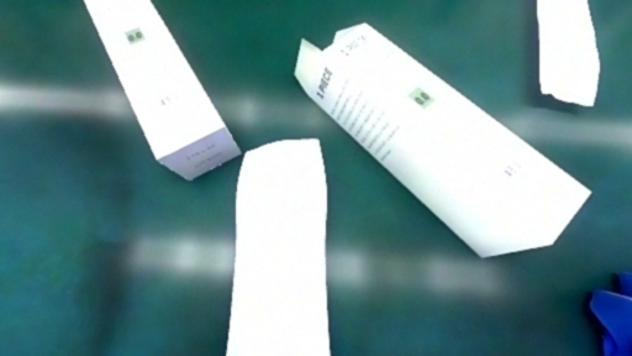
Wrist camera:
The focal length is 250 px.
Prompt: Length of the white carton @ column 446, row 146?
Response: About 18.1cm.

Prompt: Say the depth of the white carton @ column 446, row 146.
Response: It's about 14.3cm away.

